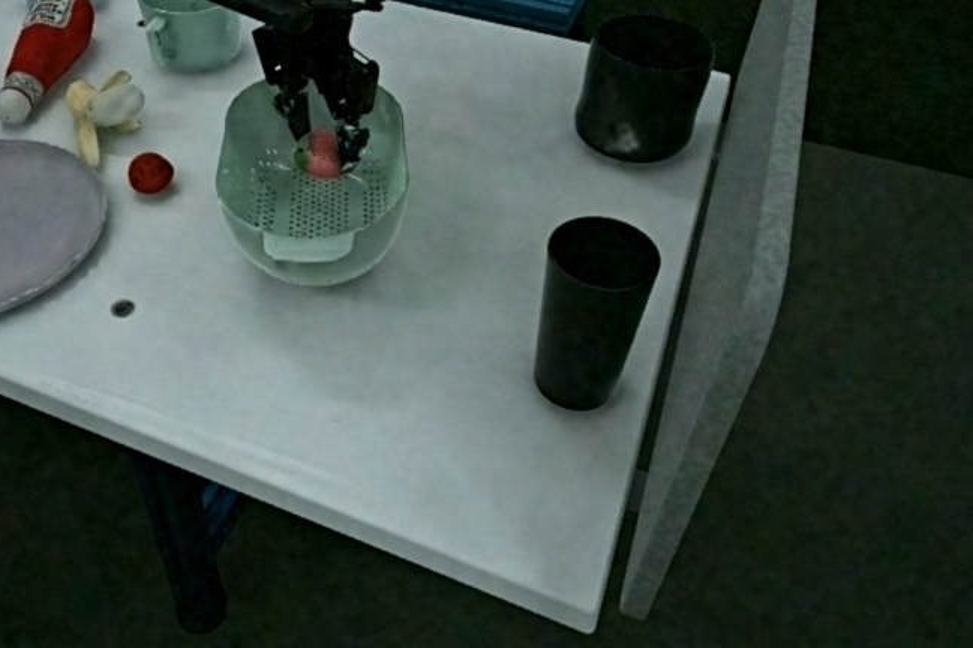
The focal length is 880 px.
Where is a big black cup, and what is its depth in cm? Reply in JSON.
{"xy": [621, 122], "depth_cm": 94.9}
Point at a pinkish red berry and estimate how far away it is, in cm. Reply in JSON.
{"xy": [315, 156], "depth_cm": 86.8}
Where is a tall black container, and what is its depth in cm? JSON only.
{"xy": [579, 348], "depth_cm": 67.2}
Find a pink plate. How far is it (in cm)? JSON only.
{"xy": [39, 203], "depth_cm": 90.7}
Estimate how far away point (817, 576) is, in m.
1.234
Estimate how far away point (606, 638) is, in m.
1.163
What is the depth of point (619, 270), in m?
0.705
